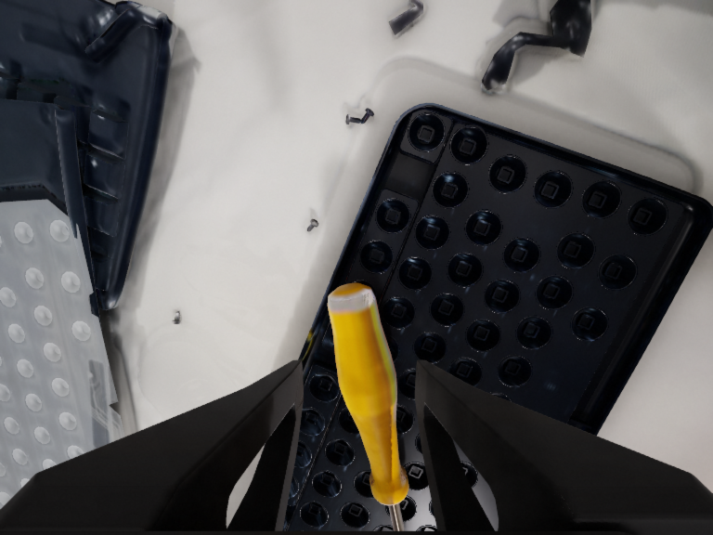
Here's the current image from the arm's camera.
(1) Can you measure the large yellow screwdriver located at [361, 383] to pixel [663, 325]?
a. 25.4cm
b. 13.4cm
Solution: b
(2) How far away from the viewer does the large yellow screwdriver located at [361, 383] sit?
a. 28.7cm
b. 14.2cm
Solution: b
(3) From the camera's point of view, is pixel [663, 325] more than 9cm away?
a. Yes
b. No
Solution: a
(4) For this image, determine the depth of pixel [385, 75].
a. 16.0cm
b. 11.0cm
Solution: a
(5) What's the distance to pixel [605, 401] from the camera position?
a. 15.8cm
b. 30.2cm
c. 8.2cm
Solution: a
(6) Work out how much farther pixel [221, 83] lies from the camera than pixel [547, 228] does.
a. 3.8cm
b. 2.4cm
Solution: b
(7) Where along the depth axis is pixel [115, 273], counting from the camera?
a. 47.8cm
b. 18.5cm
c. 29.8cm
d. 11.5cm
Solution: b
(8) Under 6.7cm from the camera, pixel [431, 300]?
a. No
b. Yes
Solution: a
